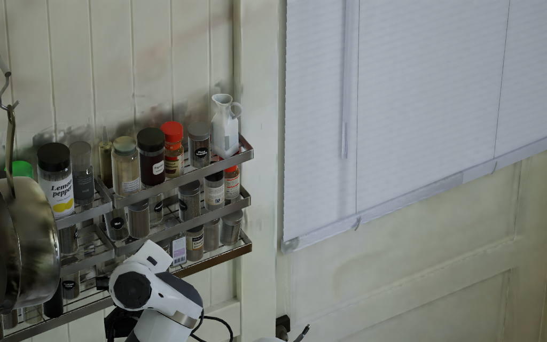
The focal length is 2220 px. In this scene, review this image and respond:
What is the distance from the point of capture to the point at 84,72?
420.6cm

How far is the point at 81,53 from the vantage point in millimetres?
4175

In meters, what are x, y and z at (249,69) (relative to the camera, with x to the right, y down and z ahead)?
(-0.047, -0.200, 4.386)

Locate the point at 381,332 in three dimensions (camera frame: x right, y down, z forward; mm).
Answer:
(260, 389, 5351)

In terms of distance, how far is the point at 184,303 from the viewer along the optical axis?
4.113 m

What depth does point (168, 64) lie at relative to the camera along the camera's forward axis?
430.5cm

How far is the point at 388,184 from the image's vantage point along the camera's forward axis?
16.412 ft

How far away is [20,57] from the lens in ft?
13.464

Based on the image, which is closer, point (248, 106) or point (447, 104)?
point (248, 106)

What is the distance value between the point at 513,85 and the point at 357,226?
1.558ft

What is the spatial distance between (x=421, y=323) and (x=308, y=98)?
0.922m

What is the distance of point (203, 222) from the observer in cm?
449.4

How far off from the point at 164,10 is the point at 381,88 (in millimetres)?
745

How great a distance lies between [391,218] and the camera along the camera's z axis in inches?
201.52

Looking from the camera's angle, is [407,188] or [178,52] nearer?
[178,52]

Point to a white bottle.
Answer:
[225,138]

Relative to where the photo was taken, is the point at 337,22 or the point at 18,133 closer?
the point at 18,133

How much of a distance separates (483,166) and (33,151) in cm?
127.9
